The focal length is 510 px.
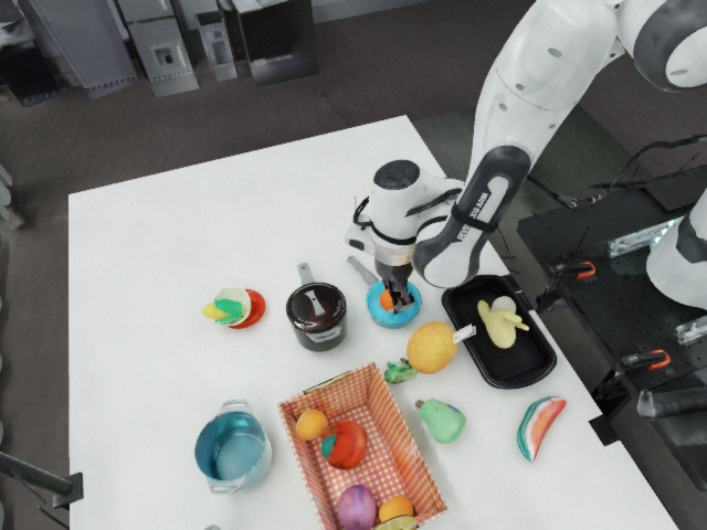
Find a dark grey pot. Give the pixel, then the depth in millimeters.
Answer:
(318, 340), 922 millimeters

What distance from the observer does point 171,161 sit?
2528mm

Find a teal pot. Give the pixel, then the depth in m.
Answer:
(220, 453), 0.895 m

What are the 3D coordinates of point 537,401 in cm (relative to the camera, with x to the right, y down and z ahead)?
(32.6, 24.2, 88.6)

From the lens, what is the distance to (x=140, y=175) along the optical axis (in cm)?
247.8

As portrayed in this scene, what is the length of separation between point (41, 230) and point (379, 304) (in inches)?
74.06

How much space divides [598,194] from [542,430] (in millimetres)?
402

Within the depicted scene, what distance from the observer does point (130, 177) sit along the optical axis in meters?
2.47

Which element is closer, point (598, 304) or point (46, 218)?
point (598, 304)

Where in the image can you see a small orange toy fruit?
[307,424]

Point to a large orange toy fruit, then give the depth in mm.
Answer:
(426, 341), 889 mm

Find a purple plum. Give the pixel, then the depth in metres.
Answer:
[354, 510], 0.773 metres

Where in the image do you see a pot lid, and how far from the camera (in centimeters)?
(328, 303), 95.6 centimeters

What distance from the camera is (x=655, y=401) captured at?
802 mm

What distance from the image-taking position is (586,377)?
174.9 centimetres

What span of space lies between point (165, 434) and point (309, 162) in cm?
74.3

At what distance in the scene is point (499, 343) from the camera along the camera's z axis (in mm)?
923

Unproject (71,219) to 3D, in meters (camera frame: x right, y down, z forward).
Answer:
(-0.675, -0.110, 1.254)

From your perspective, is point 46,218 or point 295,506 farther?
point 46,218

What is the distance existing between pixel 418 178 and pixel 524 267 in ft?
4.72

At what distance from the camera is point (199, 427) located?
3.038 feet

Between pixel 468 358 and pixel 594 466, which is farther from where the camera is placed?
pixel 468 358

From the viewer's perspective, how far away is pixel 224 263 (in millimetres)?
1152
